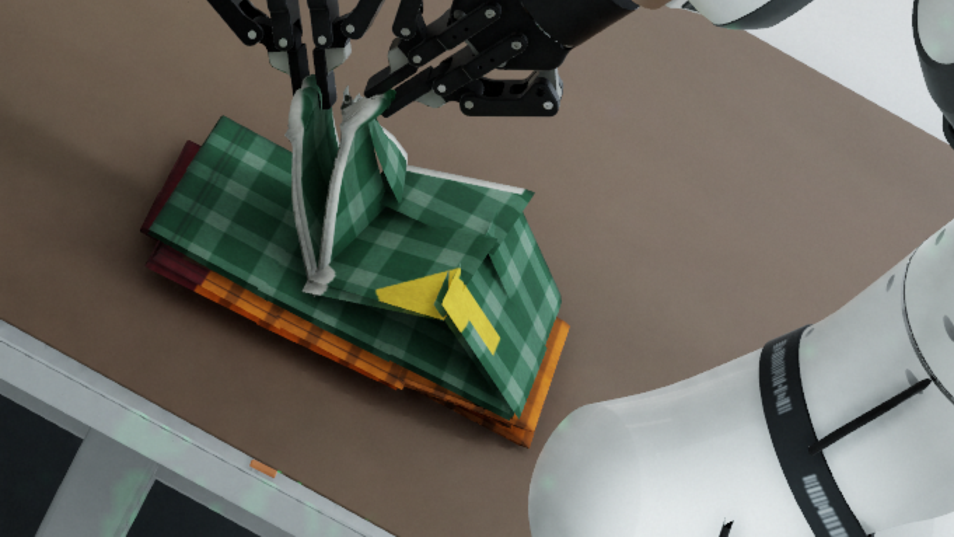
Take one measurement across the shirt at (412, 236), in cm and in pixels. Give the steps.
Actual size ≈ 24.3 cm
Opposite edges: (208, 134), (558, 309)
Size in pixels = √((558 - 208)² + (309 - 134)²) = 391 px
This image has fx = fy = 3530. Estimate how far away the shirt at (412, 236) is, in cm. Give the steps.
Depth = focal length × actual size / size in pixels = 3530 × 24.3 / 391 = 219.4 cm
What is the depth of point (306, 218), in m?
2.111
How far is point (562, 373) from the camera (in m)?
2.205
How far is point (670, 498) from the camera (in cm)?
166.5
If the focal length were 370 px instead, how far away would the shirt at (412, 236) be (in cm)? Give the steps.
Depth = focal length × actual size / size in pixels = 370 × 24.3 / 391 = 23.0 cm
